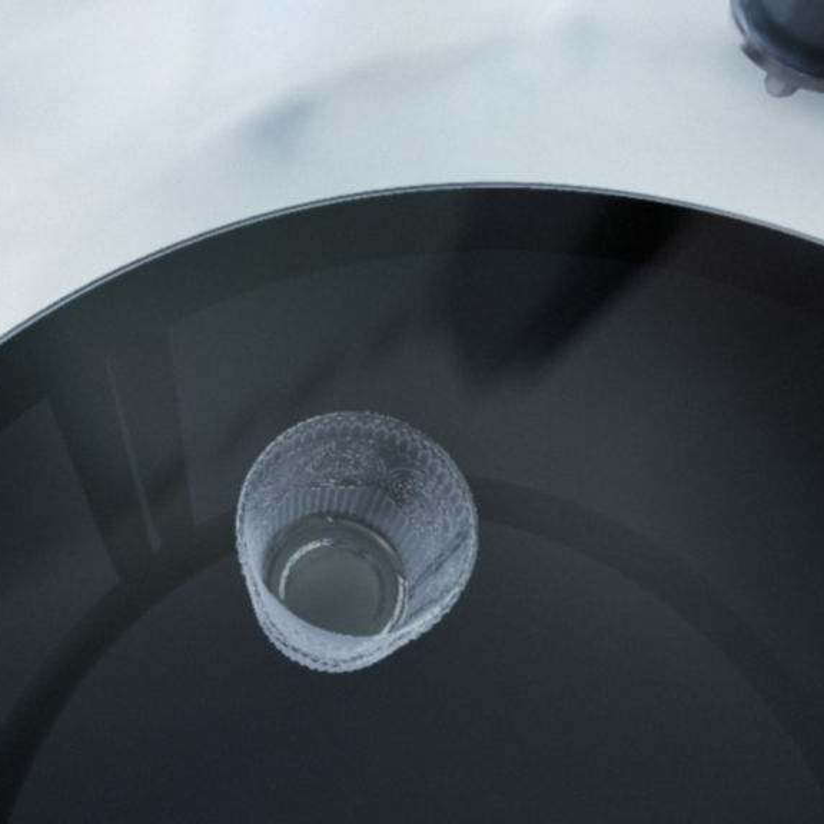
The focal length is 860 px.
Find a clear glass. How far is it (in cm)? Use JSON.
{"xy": [379, 518], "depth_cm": 35.7}
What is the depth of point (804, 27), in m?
1.015
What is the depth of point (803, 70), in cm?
105.5
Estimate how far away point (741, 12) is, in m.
1.101
